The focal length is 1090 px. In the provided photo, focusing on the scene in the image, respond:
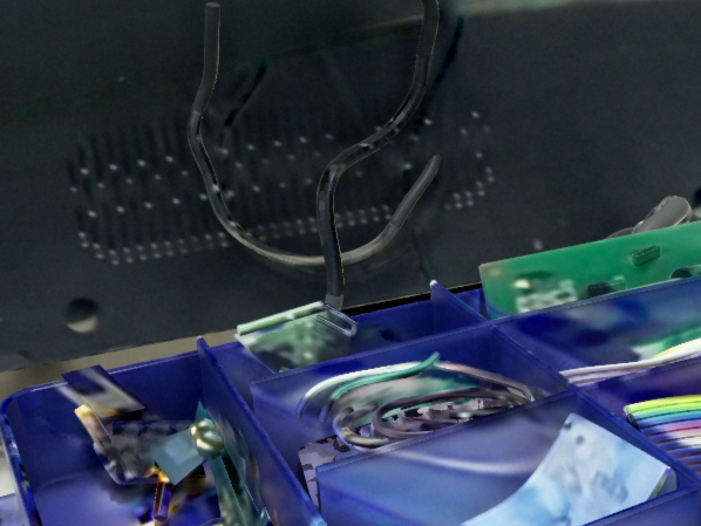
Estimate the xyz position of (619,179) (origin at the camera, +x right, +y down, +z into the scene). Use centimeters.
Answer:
(10.2, -3.2, 41.0)

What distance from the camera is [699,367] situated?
0.191 m

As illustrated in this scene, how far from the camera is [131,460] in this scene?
20.2 centimetres

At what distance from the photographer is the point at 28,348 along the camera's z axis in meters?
0.361

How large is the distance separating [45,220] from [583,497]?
22.9 cm

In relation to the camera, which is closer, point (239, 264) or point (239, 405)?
point (239, 405)

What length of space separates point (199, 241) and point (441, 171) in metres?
0.088

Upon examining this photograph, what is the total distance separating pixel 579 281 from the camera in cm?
24.0

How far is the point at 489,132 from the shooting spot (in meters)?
0.385

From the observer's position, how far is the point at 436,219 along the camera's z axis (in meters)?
0.390

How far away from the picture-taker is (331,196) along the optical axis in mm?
332

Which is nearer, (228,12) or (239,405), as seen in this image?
(239,405)

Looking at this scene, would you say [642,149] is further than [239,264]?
Yes

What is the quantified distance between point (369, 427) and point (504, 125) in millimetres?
206

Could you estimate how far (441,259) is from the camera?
396 millimetres

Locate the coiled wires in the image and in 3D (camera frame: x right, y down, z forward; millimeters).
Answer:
(467, 405), at (23, 28, 210)

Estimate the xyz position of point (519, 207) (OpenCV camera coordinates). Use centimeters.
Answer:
(6.3, -2.0, 39.9)

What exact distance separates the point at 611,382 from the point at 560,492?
0.022m
